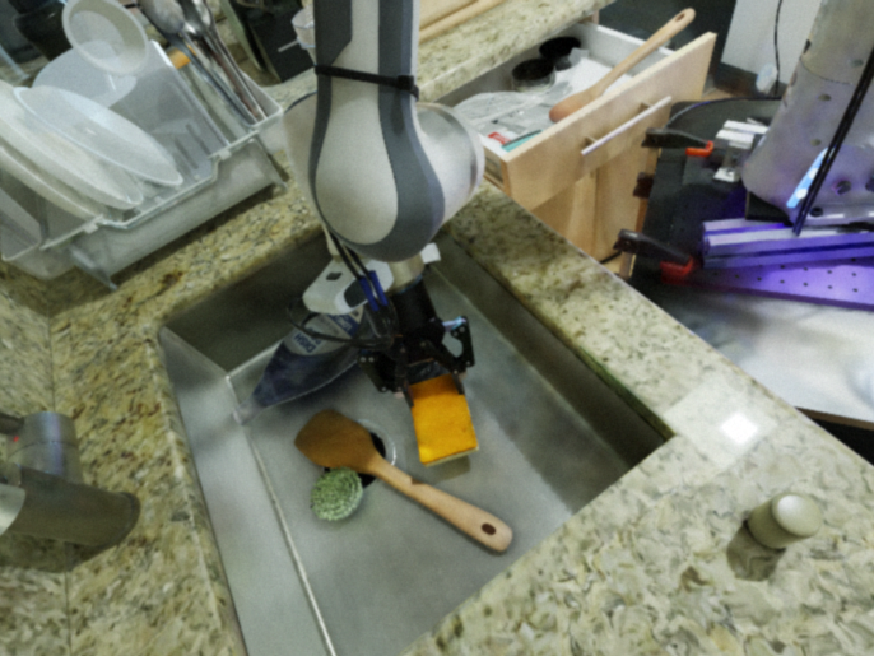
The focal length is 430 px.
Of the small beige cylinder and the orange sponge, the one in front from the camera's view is the small beige cylinder.
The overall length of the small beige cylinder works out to 5.0 centimetres.
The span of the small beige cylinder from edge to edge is 3.4 centimetres.
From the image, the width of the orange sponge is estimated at 7.2 centimetres.
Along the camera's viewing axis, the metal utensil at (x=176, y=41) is 58.4 centimetres out.
